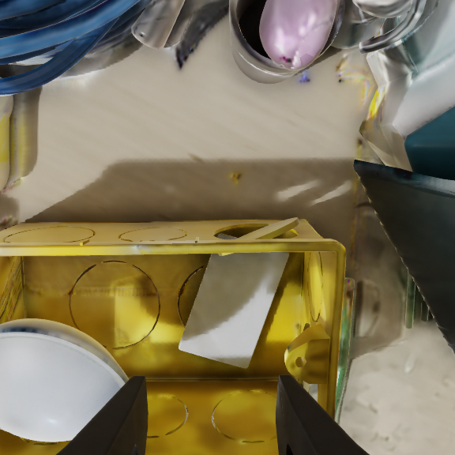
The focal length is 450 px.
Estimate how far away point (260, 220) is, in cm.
15.2
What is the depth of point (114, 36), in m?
0.138
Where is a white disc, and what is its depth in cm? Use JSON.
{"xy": [77, 379], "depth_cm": 9.8}
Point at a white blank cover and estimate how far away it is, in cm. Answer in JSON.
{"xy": [223, 310], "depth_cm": 15.0}
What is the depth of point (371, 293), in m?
0.161
